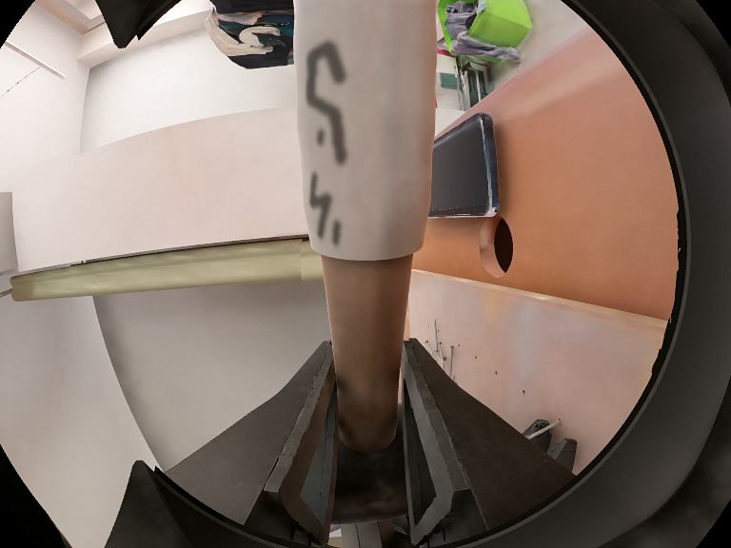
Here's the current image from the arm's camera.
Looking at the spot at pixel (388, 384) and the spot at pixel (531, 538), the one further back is the spot at pixel (388, 384).
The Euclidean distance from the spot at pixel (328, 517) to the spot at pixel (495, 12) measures 1.33 m.
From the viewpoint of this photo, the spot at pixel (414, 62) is 0.04 m away.
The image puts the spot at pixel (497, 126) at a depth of 0.19 m.
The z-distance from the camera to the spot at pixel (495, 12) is 0.72 m.
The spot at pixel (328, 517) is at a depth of 0.07 m.
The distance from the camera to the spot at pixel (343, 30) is 0.04 m.
